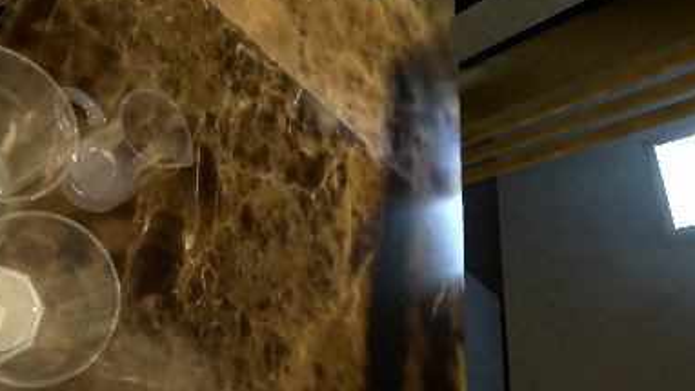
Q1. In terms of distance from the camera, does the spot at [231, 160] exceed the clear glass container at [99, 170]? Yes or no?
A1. Yes

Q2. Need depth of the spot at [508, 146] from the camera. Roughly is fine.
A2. 41 inches

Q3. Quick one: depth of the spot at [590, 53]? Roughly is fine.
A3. 41 inches

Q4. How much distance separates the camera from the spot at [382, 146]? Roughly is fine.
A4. 26 inches

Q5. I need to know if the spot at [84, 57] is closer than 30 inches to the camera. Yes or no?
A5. Yes

